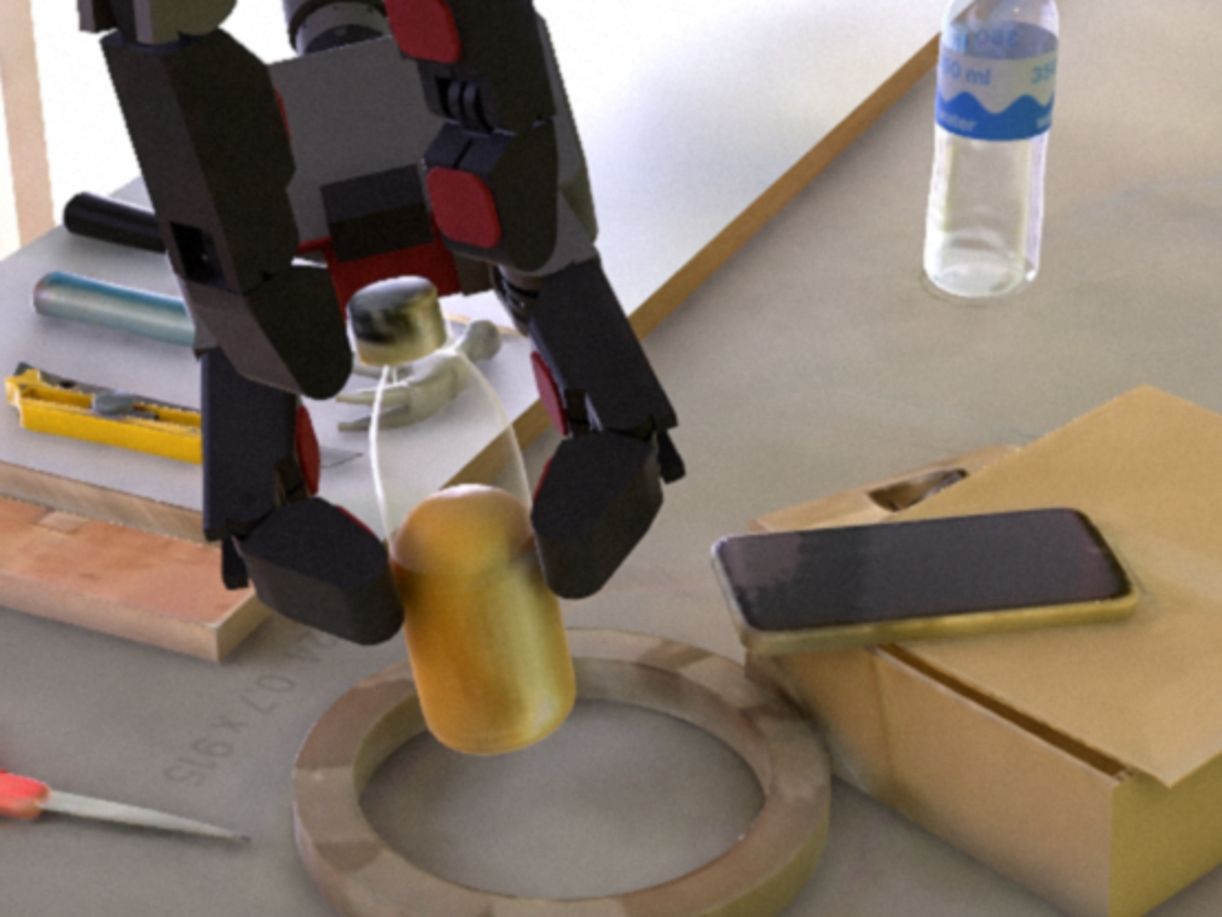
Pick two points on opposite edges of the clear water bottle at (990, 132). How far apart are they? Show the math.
True span ≈ 6.2 cm
Edge pixels: (935, 128), (1049, 137)
Apparent span = √((1049 − 935)² + (137 − 128)²) = 114 px
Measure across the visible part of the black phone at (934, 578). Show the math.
True span ≈ 16.6 cm
Edge pixels: (723, 598), (1120, 561)
Apparent span = √((1120 − 723)² + (598 − 561)²) = 399 px
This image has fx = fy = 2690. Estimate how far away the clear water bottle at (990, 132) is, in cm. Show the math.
Distance from the camera = focal length × true span ÷ apparent span = 2690 × 6.2 ÷ 114 = 146.3 cm
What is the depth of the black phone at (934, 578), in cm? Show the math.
Distance from the camera = focal length × true span ÷ apparent span = 2690 × 16.6 ÷ 399 = 111.9 cm
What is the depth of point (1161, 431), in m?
1.22
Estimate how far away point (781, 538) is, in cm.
111.9
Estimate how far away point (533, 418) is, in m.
1.34
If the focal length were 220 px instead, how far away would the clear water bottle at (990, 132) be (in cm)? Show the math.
Distance from the camera = focal length × true span ÷ apparent span = 220 × 6.2 ÷ 114 = 12.0 cm
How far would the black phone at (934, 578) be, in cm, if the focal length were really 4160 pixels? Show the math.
Distance from the camera = focal length × true span ÷ apparent span = 4160 × 16.6 ÷ 399 = 173.1 cm
